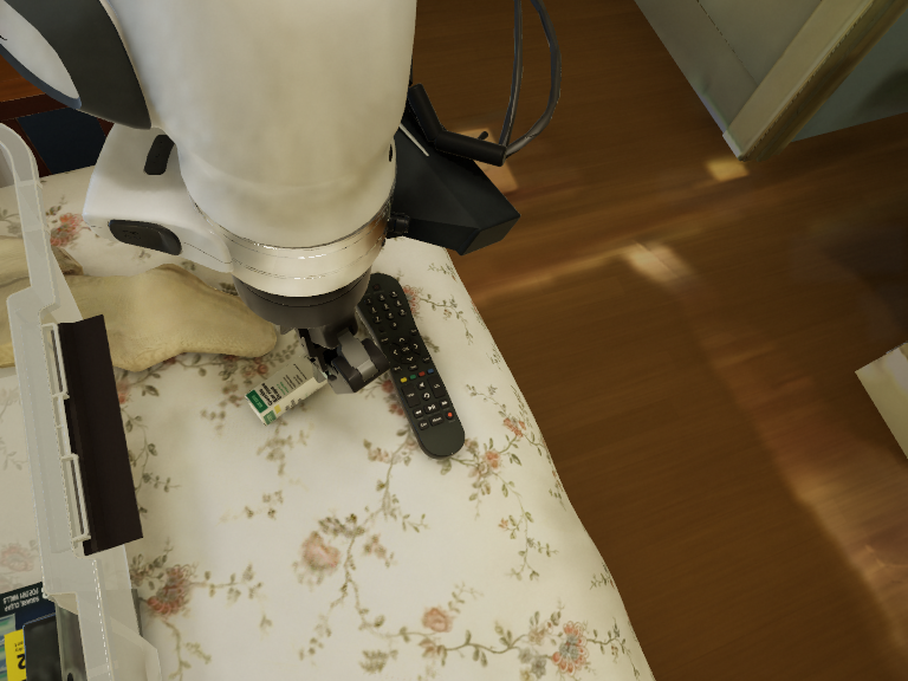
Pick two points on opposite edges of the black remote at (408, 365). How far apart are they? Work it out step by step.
Physical size ≈ 4.2 cm
Endpoints: (389, 375), (430, 356)
Size in the image = √((430 - 389)² + (375 - 356)²) = 45 px
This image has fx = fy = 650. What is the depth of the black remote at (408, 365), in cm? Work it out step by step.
Distance = focal length × physical size / size in the image = 650 × 4.2 / 45 = 60.7 cm
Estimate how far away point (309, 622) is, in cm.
51.8
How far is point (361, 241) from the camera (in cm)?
27.5
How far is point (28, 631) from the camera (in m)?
0.427
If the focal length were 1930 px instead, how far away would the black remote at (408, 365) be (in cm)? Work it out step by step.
Distance = focal length × physical size / size in the image = 1930 × 4.2 / 45 = 180.1 cm
